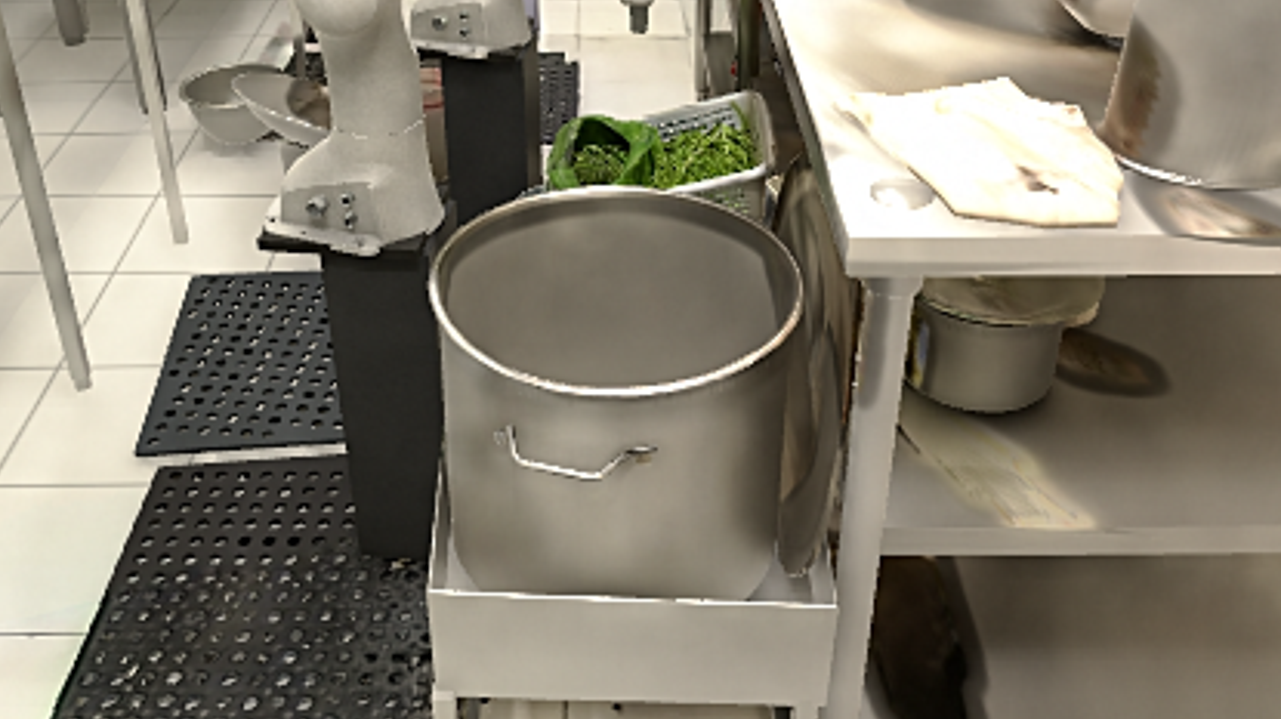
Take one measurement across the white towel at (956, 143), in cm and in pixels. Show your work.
True size: about 19.7 cm
Edge pixels: (868, 132), (1117, 165)
Size in pixels = sqrt((1117 - 868)^2 + (165 - 132)^2) = 251 px
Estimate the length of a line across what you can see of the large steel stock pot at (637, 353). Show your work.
True size: about 32.0 cm
Edge pixels: (444, 386), (786, 397)
Size in pixels = sqrt((786 - 444)^2 + (397 - 386)^2) = 342 px
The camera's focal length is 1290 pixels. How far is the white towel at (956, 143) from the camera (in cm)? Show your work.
Distance from the camera = focal length * true size / size in pixels = 1290 * 19.7 / 251 = 101.2 cm
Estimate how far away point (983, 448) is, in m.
1.250
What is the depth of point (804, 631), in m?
1.173
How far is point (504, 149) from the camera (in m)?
2.188
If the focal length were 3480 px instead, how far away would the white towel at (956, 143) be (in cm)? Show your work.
Distance from the camera = focal length * true size / size in pixels = 3480 * 19.7 / 251 = 273.1 cm
